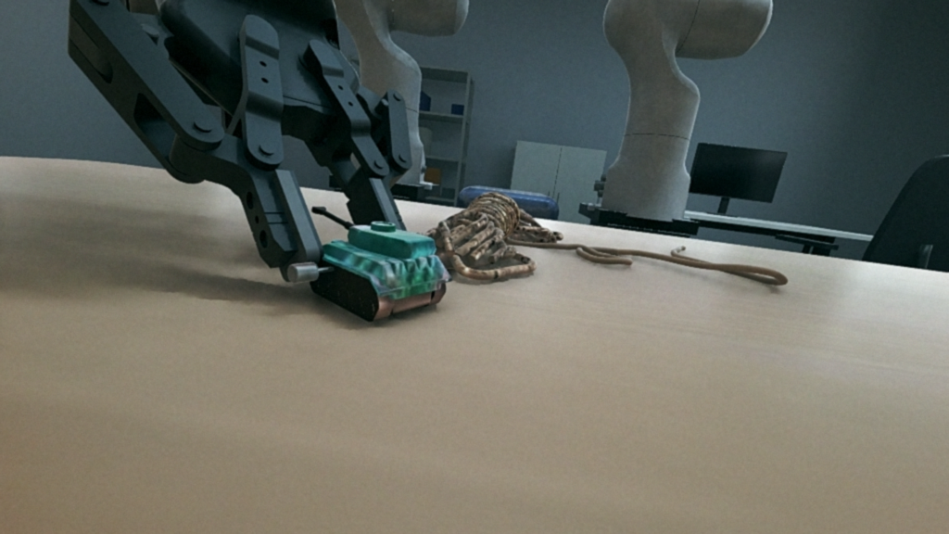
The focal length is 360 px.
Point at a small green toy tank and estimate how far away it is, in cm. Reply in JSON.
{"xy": [385, 270], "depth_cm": 11.7}
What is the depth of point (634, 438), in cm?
8.0
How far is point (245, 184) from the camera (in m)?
0.13
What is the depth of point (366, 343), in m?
0.11
